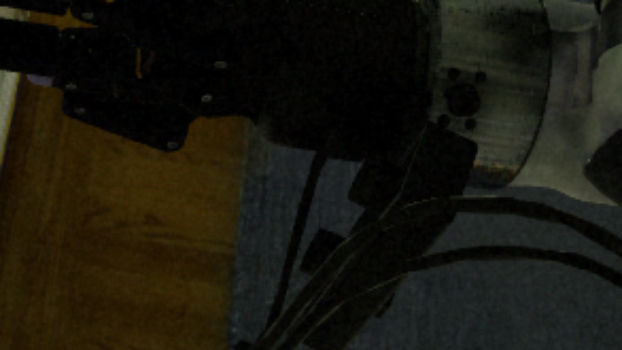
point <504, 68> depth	54.2 centimeters
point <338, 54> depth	53.3 centimeters
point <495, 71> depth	54.2 centimeters
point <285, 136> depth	55.0 centimeters
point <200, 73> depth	55.7 centimeters
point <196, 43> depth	52.9 centimeters
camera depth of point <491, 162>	55.8 centimeters
